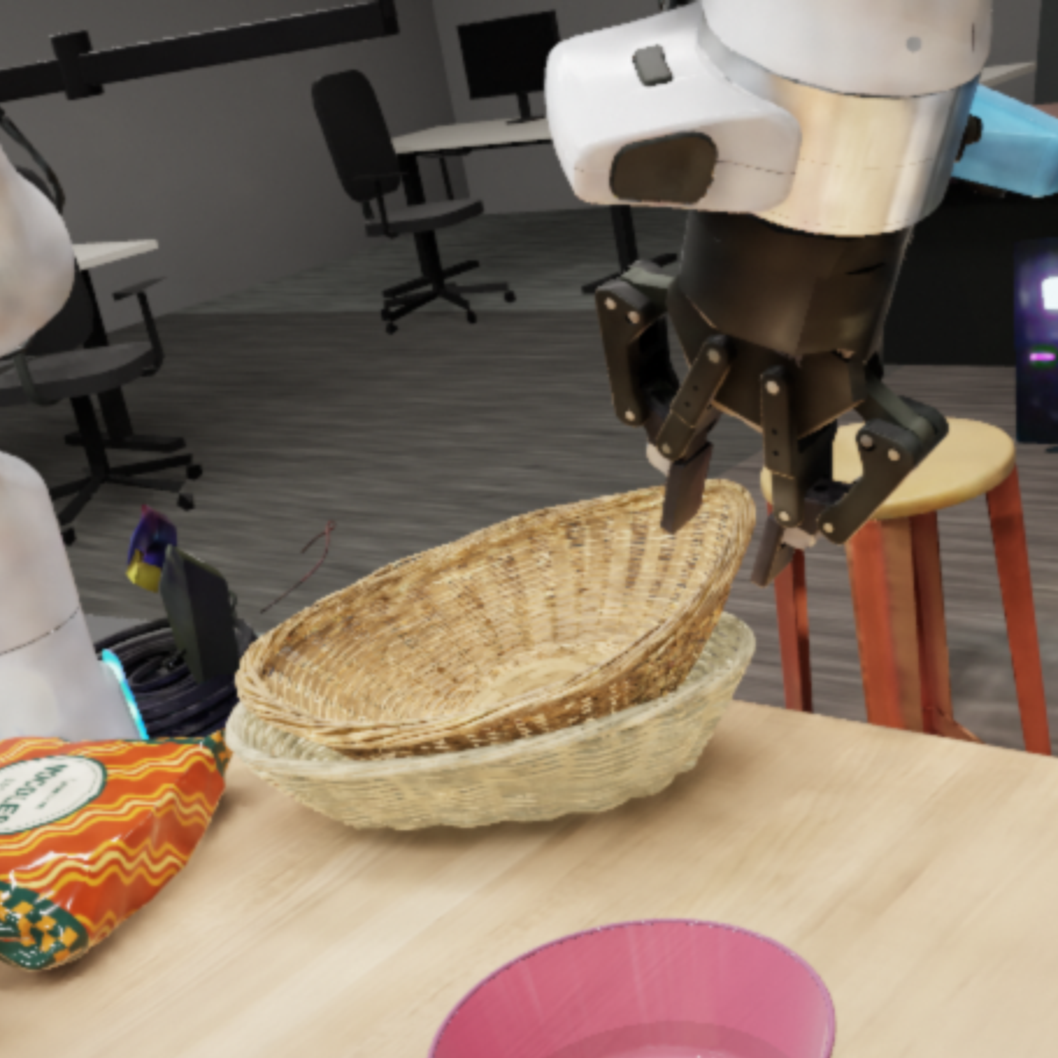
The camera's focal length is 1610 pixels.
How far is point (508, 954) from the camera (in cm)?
59.9
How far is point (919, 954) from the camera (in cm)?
55.9
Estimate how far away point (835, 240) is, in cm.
50.2
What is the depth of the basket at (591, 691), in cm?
66.1
